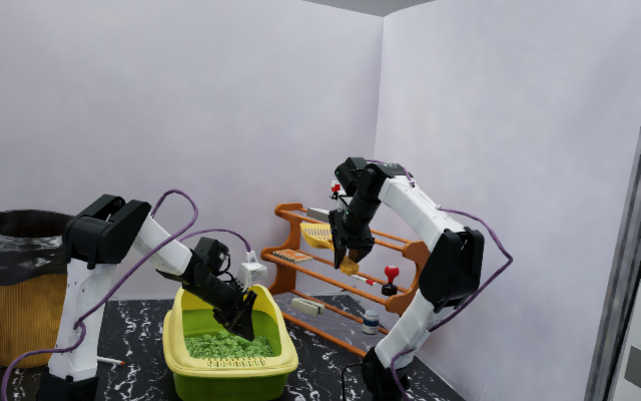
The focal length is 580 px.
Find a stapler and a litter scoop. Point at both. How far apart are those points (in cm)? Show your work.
Stapler: pixel (312, 307), depth ≈ 168.8 cm
Litter scoop: pixel (326, 243), depth ≈ 136.0 cm
Gap across the image ≈ 21.2 cm
Depth gap = 168.8 − 136.0 = 32.8 cm
Total distance = √(gap across the image² + depth gap²) = √(21.2² + 32.8²) = 39.1 cm
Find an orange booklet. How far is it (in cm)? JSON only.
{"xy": [300, 259], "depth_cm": 174.5}
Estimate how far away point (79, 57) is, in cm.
155.9
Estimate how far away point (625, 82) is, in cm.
101.3
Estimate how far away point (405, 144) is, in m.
1.660
